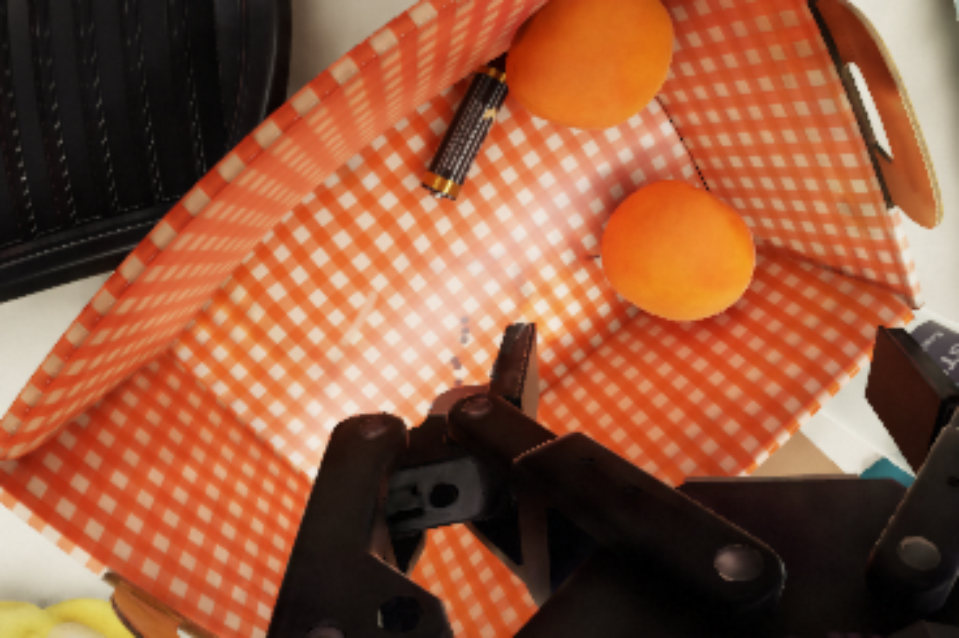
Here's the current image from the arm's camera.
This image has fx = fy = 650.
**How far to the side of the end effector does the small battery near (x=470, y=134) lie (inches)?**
2.8 inches left

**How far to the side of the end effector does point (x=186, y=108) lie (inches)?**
6.7 inches left

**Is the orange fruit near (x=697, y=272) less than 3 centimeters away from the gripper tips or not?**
no

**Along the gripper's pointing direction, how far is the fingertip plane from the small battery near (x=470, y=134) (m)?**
approximately 0.069 meters

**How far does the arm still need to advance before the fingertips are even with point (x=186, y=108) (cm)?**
approximately 5.0 centimeters

